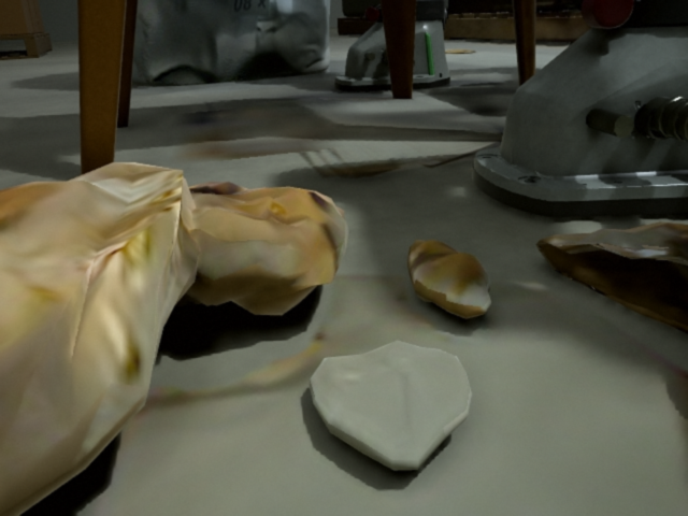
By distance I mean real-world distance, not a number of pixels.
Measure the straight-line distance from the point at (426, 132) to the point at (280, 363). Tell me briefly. 0.527 m or so.
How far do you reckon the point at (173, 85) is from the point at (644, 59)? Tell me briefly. Somewhere around 1.194 m.
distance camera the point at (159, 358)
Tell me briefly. Depth: 0.267 m.
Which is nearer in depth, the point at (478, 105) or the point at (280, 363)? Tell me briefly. The point at (280, 363), it seems.
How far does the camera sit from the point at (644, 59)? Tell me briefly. Roughly 0.401 m from the viewpoint.
